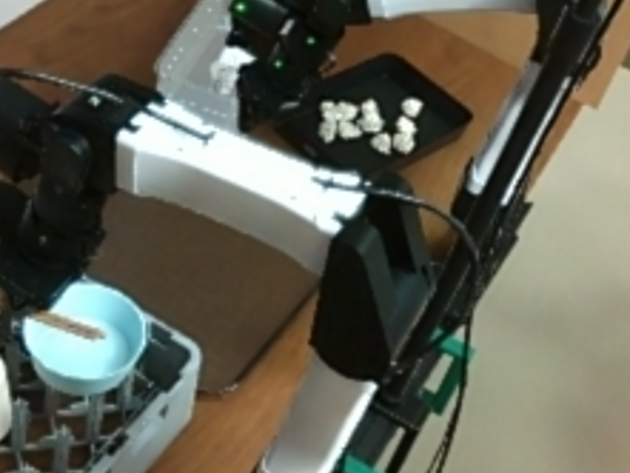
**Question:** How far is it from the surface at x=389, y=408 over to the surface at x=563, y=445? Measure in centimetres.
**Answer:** A string stretched from the surface at x=389, y=408 to the surface at x=563, y=445 would measure 115 cm.

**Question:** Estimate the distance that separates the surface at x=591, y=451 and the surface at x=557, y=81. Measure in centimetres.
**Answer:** The distance from the surface at x=591, y=451 to the surface at x=557, y=81 is 153 cm.

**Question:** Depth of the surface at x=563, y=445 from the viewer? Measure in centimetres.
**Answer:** Relative to the camera, the surface at x=563, y=445 sits at a depth of 227 cm.

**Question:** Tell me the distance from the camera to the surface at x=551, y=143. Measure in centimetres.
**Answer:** Measured from the camera, the surface at x=551, y=143 is 170 cm away.

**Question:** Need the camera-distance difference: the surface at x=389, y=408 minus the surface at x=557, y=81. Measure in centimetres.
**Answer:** Depth-wise, the surface at x=389, y=408 exceeds the surface at x=557, y=81 by 33 cm.

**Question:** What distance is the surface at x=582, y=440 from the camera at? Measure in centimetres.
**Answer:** The surface at x=582, y=440 lies at roughly 229 cm from the camera.

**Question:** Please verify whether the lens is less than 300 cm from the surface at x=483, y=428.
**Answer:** Yep.

